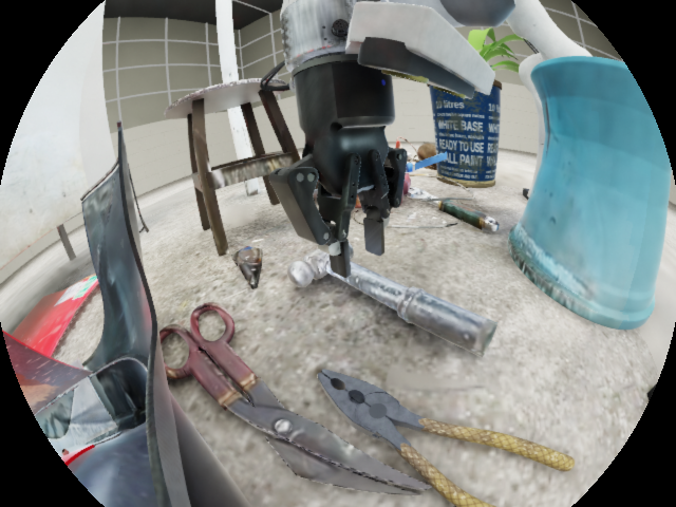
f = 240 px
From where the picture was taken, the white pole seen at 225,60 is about 46.8 centimeters away.
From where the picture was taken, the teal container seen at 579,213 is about 15.1 centimeters away.
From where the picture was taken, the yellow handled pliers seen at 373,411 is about 11.9 centimeters away.
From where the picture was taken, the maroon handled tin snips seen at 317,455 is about 10.3 centimeters away.
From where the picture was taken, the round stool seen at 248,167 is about 35.1 centimeters away.
